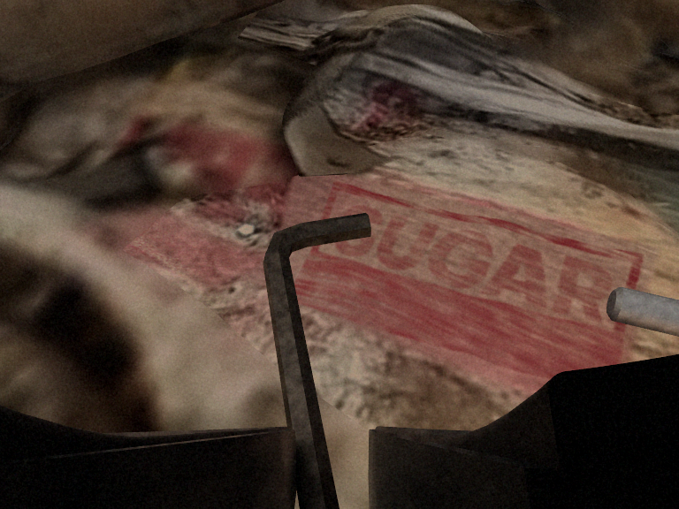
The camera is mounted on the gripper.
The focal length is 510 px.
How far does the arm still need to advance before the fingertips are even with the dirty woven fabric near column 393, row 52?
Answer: ~28.7 cm
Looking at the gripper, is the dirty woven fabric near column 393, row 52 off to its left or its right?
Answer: right
